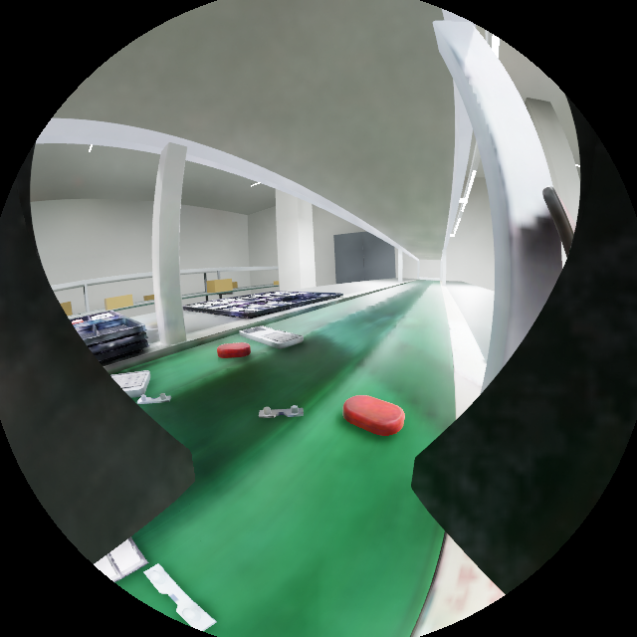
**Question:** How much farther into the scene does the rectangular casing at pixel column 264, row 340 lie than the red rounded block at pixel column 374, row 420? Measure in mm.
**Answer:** 234 mm

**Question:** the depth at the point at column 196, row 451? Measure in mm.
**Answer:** 138 mm

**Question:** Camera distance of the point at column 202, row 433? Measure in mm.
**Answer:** 160 mm

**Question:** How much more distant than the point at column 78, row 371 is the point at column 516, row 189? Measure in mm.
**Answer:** 65 mm

